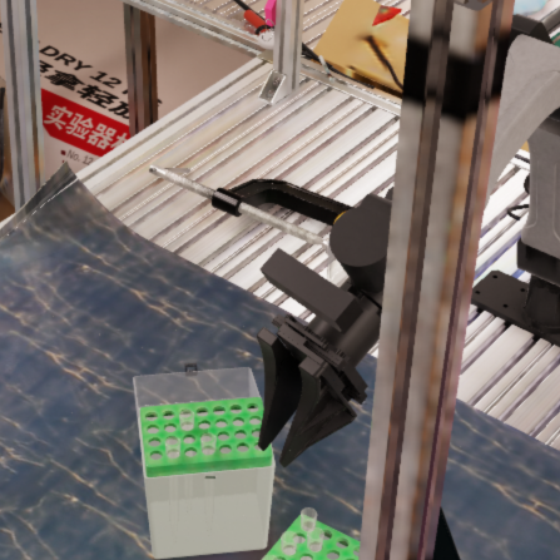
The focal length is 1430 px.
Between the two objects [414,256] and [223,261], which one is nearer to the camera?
[414,256]

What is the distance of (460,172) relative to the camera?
582mm

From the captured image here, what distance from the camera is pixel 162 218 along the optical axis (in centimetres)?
188.1

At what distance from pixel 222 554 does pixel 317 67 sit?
96.1cm

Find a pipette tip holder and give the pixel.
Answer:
[238, 509]

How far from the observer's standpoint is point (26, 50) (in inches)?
66.05

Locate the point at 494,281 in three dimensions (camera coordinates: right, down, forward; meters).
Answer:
(0.265, 0.002, 1.782)

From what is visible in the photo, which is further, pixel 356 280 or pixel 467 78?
pixel 356 280

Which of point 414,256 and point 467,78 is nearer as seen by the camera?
point 467,78

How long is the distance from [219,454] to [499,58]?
84.4 centimetres

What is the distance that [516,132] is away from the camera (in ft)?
4.368

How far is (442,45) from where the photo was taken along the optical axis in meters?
0.564

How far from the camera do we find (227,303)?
1749 millimetres

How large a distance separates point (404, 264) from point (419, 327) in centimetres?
3.2

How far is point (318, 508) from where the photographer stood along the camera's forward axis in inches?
58.88

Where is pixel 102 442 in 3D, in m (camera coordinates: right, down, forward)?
(-0.195, 0.178, 1.560)

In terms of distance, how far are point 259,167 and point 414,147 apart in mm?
1397

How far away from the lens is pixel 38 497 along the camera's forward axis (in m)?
1.495
